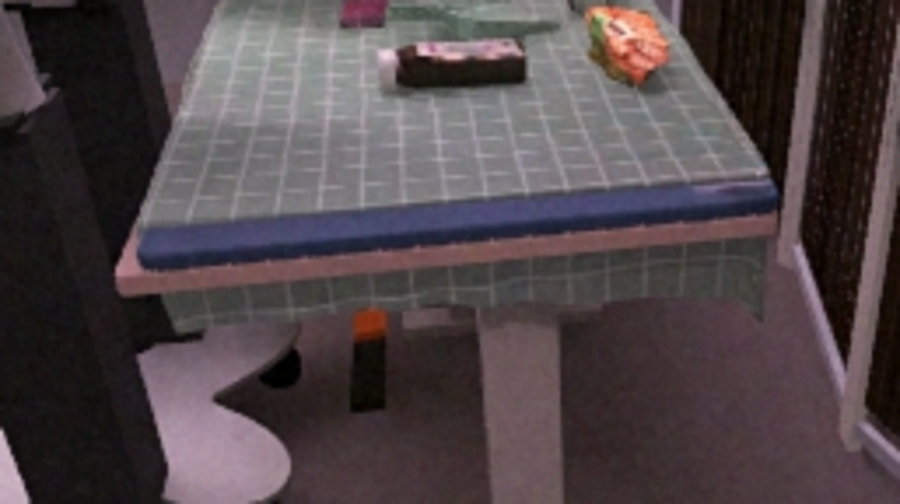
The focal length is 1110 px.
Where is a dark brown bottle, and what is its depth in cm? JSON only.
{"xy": [509, 61], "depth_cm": 122.8}
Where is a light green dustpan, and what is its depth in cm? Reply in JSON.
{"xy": [464, 8], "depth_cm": 147.5}
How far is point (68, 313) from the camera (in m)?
1.30
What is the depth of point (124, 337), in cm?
145.3
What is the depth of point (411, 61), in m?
1.21
